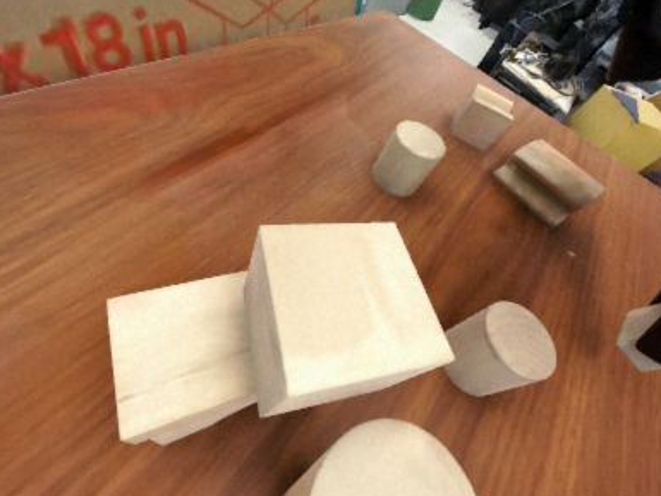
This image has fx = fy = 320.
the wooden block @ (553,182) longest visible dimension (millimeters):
52
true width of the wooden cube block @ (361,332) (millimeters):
37
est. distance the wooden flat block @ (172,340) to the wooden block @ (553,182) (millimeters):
229
